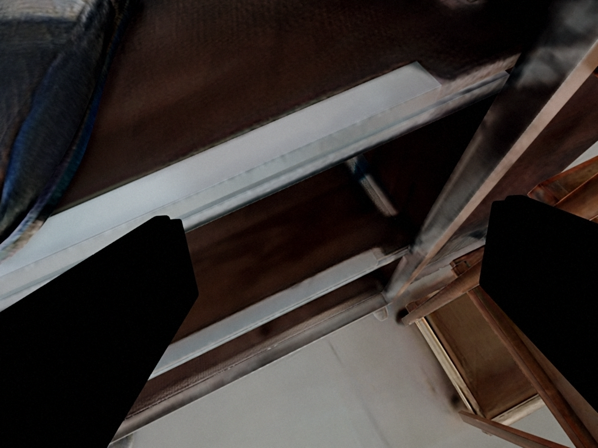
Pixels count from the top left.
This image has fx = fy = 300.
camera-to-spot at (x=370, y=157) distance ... 494 millimetres
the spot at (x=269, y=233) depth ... 476 millimetres
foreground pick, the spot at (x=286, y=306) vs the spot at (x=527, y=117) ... the spot at (x=527, y=117)
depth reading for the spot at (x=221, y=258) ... 466 millimetres
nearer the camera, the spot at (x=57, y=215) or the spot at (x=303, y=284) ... the spot at (x=57, y=215)
